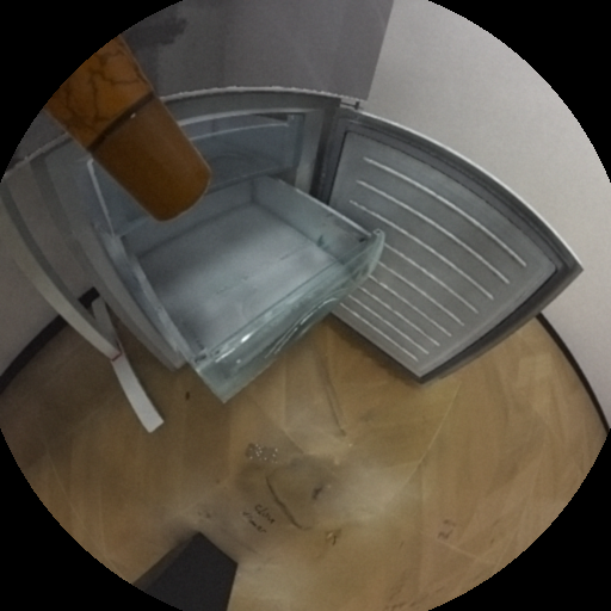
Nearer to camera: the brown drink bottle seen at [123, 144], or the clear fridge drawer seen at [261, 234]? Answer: brown drink bottle
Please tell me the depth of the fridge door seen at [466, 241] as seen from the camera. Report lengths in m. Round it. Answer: 0.32
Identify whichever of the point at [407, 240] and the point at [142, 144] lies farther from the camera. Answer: point at [407, 240]
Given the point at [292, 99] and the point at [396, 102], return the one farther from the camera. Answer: point at [396, 102]
